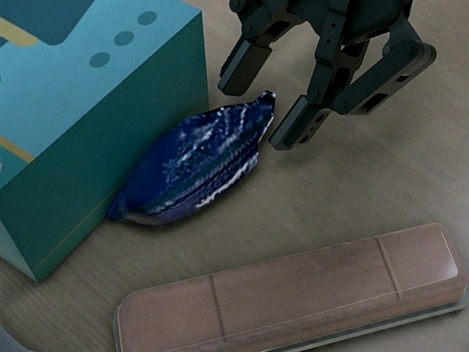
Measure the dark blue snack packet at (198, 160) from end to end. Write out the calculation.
True span ≈ 12.2 cm
Edges: (117, 220), (275, 104)
Span in pixels = √((275 - 117)² + (220 - 104)²) = 196 px
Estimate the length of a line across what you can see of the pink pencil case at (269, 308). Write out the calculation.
True span ≈ 18.5 cm
Edges: (115, 344), (462, 264)
Span in pixels = √((462 - 115)² + (344 - 264)²) = 356 px
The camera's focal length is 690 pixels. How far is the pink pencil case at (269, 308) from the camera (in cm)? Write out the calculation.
Distance from the camera = focal length · true span / span in pixels = 690 · 18.5 / 356 = 35.9 cm
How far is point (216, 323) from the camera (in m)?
0.35
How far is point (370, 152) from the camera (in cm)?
44.6
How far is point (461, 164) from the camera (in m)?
0.45
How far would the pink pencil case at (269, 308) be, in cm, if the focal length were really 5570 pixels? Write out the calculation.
Distance from the camera = focal length · true span / span in pixels = 5570 · 18.5 / 356 = 289.5 cm
